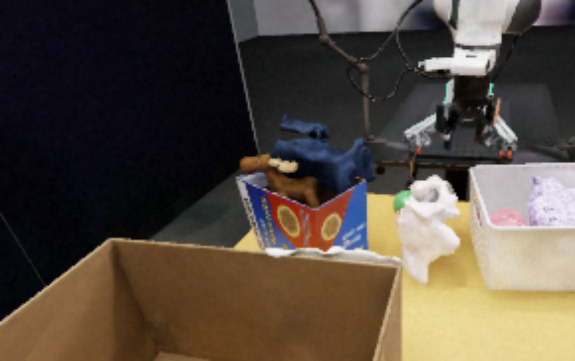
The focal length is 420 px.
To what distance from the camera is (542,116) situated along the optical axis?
1.471m

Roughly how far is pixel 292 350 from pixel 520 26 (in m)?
0.771

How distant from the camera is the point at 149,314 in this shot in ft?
2.501

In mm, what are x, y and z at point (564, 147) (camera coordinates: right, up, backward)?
(860, 98, -1189)

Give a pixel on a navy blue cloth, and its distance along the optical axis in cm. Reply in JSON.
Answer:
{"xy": [336, 163], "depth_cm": 85.0}

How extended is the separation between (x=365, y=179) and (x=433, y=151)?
50.1cm

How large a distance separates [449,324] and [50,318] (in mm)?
652

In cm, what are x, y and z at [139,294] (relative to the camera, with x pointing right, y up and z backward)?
(-24.1, -20.2, -74.6)

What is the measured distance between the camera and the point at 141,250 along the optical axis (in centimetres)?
69.2

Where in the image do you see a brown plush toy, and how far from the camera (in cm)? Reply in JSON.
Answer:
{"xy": [264, 161], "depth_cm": 91.2}

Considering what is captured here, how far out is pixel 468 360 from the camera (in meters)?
0.660

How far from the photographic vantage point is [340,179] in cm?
84.5

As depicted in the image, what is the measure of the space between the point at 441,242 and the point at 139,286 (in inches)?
22.14

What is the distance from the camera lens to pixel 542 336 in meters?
0.674

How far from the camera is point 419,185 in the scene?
2.835ft

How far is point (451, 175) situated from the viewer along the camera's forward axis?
128.6cm

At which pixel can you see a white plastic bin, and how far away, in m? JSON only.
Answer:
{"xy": [552, 252], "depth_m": 0.728}
